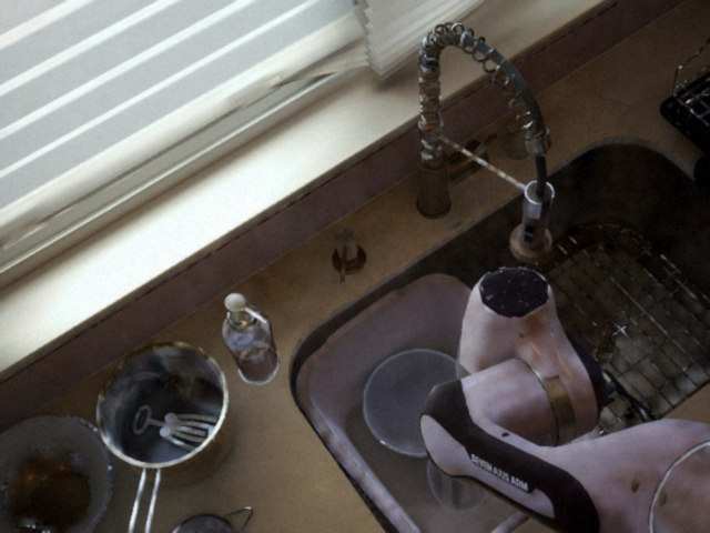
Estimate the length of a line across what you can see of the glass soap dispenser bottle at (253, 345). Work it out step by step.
Actual size ≈ 6.3 cm
Edge pixels: (230, 353), (273, 339)
Apparent size = √((273 − 230)² + (353 − 339)²) = 45 px
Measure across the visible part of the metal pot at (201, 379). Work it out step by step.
Actual size ≈ 16.6 cm
Edge pixels: (111, 449), (233, 414)
Apparent size = √((233 − 111)² + (449 − 414)²) = 127 px
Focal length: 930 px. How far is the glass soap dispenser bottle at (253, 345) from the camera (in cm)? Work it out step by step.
Distance from the camera = focal length × actual size / apparent size = 930 × 6.3 / 45 = 130.2 cm
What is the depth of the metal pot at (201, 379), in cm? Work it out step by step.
Distance from the camera = focal length × actual size / apparent size = 930 × 16.6 / 127 = 121.6 cm
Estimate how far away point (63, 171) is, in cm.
110.8
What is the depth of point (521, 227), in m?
1.16
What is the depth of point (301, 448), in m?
1.27
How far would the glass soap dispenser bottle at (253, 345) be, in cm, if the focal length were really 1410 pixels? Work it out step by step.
Distance from the camera = focal length × actual size / apparent size = 1410 × 6.3 / 45 = 197.4 cm
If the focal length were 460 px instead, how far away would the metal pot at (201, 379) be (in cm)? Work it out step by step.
Distance from the camera = focal length × actual size / apparent size = 460 × 16.6 / 127 = 60.1 cm
